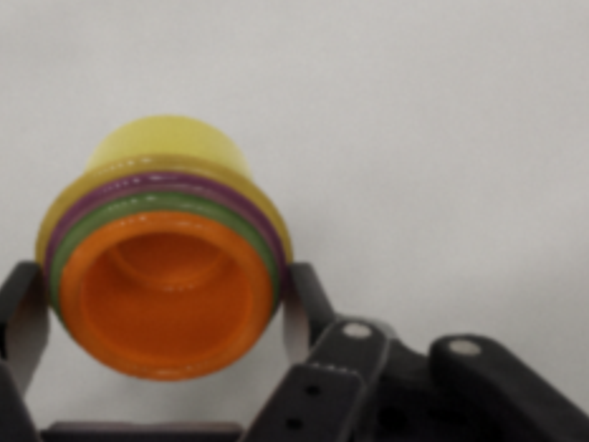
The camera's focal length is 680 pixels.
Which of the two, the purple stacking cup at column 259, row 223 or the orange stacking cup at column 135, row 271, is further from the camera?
The orange stacking cup
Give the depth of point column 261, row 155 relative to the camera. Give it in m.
0.344 m
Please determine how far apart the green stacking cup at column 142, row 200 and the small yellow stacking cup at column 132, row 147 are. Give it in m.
0.026 m
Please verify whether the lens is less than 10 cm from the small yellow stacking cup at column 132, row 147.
No
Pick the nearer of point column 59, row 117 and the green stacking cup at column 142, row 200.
The green stacking cup at column 142, row 200
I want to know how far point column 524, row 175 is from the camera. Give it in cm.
33.5 cm
